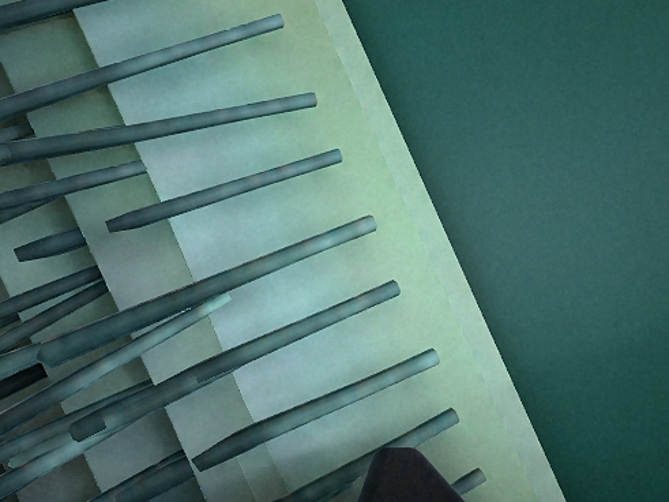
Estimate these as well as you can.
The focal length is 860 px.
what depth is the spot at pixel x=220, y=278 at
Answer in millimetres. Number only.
95
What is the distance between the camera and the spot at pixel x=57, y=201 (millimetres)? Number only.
94
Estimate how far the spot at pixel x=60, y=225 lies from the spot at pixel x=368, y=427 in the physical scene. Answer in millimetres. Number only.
41
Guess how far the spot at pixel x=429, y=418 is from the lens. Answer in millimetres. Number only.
101
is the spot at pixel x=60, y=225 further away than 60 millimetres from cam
yes
